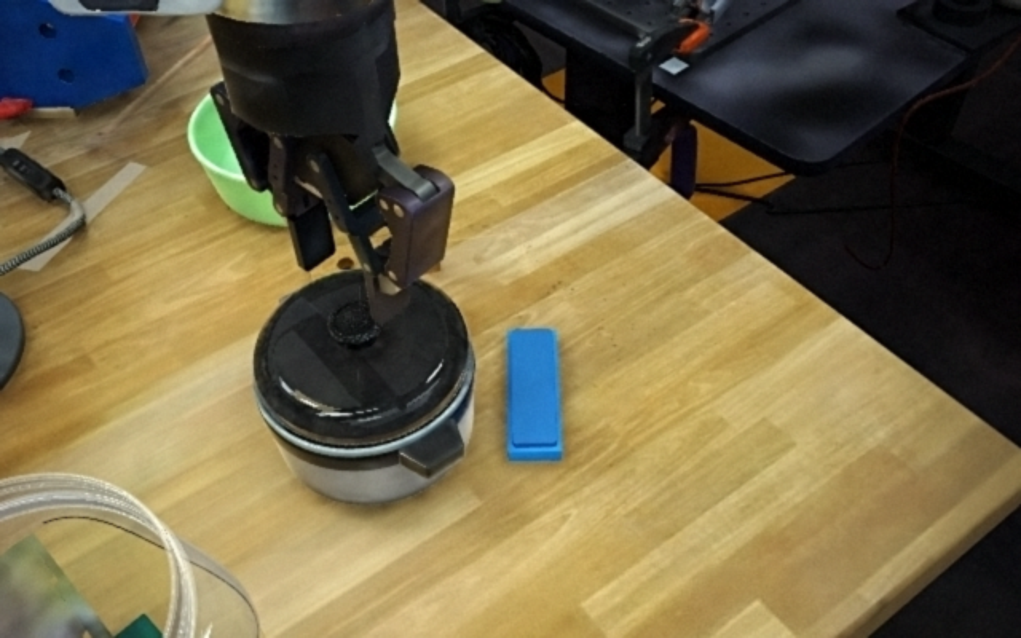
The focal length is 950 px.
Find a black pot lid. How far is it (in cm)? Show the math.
Location: (383, 372)
Opposite edges: (255, 342), (465, 375)
Span in the image = sqrt((465 - 255)**2 + (375 - 342)**2) = 213 px
Actual span ~ 12.0 cm
Distance from the camera = focal length * actual span / span in the image = 950 * 12.0 / 213 = 53.5 cm
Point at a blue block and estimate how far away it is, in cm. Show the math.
Location: (527, 407)
Opposite edges: (507, 394), (559, 394)
Span in the image = 559 - 507 = 52 px
Actual span ~ 3.2 cm
Distance from the camera = focal length * actual span / span in the image = 950 * 3.2 / 52 = 58.5 cm
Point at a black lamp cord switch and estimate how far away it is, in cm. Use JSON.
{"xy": [45, 179], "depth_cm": 72.9}
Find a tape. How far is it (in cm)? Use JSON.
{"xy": [110, 193], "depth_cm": 74.2}
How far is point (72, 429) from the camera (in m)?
0.59
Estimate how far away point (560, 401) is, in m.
0.59
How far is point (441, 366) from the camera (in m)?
0.52
